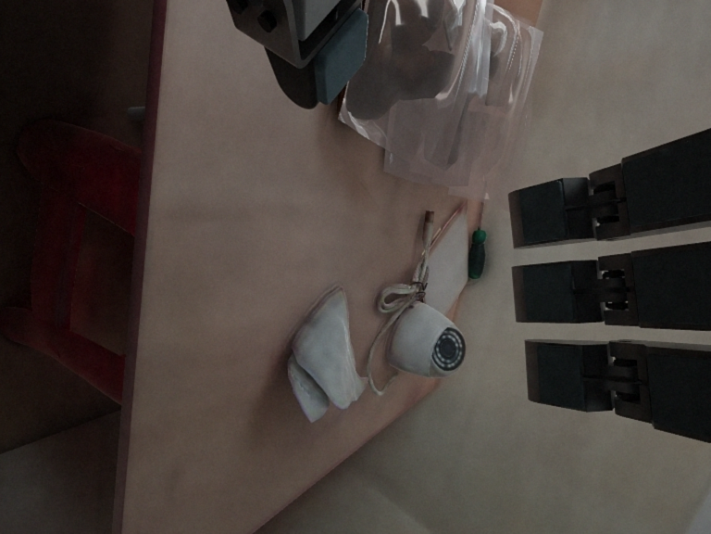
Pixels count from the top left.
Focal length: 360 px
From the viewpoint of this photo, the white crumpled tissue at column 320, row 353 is 283 mm away.
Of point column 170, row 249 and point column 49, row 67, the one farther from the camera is point column 49, row 67.
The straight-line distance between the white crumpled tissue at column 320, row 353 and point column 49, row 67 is 670 mm.
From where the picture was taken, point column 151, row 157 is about 176 mm away.
